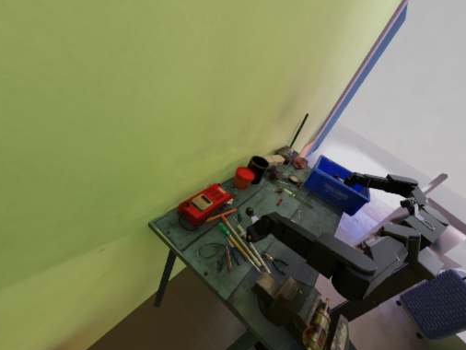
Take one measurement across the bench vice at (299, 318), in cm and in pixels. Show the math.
Physical span ≈ 16.7 cm
Edges: (288, 332), (321, 294)
Span in pixels = √((321 − 288)² + (332 − 294)²) = 50 px
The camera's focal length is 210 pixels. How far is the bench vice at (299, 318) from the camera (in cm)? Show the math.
Depth = focal length × physical span ÷ span in pixels = 210 × 16.7 ÷ 50 = 70.1 cm
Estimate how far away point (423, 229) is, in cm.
84.0
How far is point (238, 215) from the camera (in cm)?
104.8
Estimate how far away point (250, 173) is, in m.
1.229
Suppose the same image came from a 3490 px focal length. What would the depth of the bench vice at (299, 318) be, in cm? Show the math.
Depth = focal length × physical span ÷ span in pixels = 3490 × 16.7 ÷ 50 = 1165.7 cm
